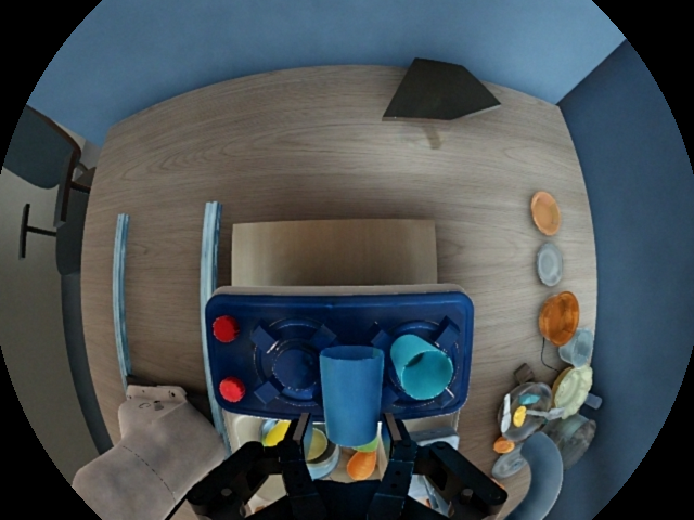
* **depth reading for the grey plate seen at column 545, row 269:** 0.307 metres
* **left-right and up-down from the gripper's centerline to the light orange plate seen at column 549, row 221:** 0.341 metres right, 0.197 metres up
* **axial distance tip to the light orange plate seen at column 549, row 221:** 0.150 metres
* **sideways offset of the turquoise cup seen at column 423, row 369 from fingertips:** 0.054 metres right
